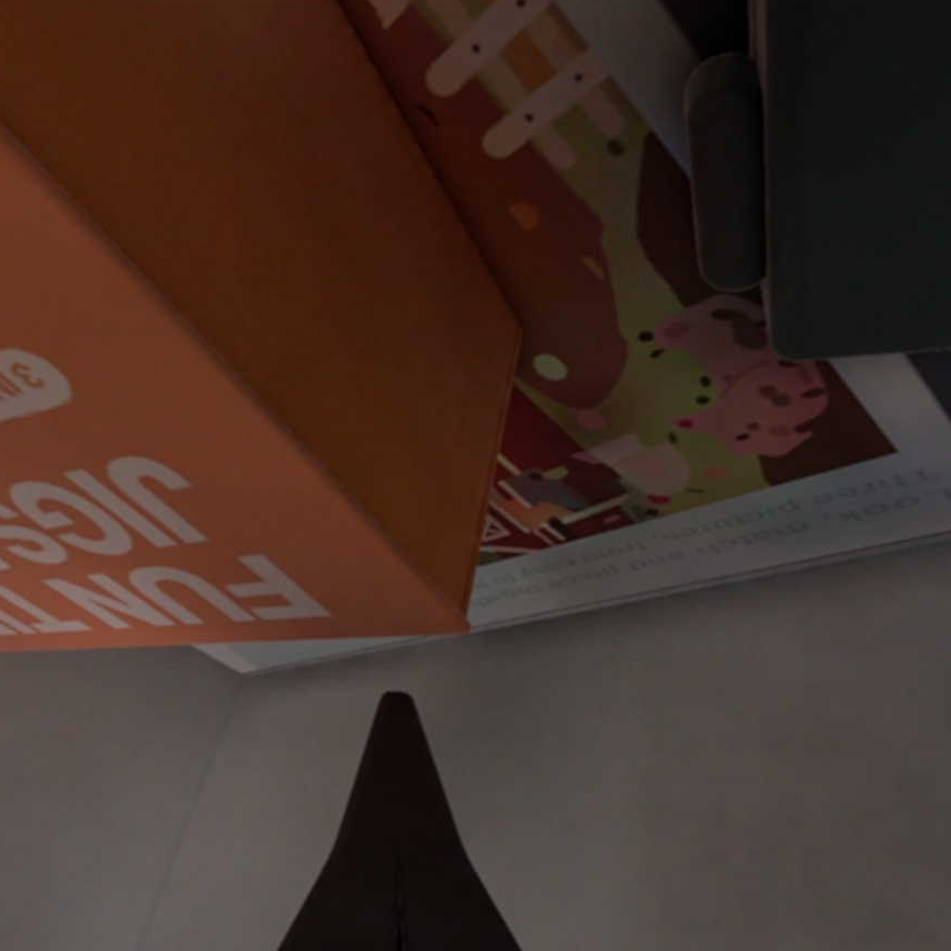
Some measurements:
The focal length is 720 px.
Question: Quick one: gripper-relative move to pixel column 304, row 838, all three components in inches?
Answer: To get to pixel column 304, row 838: 1.1 in to the left, 5.1 in down and 1.9 in forward.

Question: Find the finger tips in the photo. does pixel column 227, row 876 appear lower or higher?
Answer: In the photo, pixel column 227, row 876 appears lower than the finger tips.

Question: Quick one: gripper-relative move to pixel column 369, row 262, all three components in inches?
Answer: To get to pixel column 369, row 262: 0.1 in to the left, 3.0 in up and 0.3 in forward.

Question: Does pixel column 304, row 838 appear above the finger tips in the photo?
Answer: No.

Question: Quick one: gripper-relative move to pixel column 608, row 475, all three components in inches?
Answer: To get to pixel column 608, row 475: 1.8 in to the right, 0.6 in up and 1.8 in forward.

